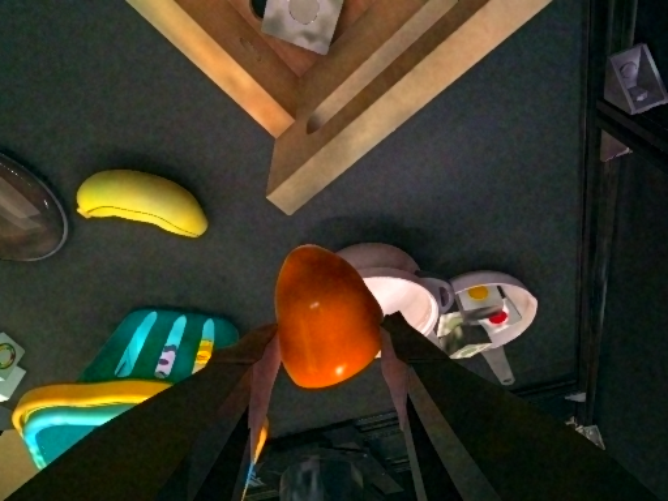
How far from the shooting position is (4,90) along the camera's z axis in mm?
243

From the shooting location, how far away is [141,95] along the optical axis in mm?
249

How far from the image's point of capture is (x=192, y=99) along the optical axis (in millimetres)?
253

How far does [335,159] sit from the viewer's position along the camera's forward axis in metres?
0.139

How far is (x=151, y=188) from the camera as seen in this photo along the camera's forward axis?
26.6 cm

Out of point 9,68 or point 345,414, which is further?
point 345,414

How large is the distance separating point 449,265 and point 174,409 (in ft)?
1.096

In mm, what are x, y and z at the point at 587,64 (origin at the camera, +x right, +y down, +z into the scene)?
(167, -123, 245)

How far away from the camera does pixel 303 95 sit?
0.202 m

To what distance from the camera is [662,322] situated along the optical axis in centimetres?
31.0

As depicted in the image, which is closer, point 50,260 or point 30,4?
point 30,4

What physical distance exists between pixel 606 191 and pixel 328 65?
0.830 ft

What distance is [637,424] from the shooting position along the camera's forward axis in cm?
43.6

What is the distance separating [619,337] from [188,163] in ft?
1.524

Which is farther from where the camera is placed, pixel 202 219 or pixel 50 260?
pixel 50 260

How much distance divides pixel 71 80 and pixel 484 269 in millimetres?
374

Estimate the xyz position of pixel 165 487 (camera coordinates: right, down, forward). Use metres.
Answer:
(-0.024, 0.033, 0.052)
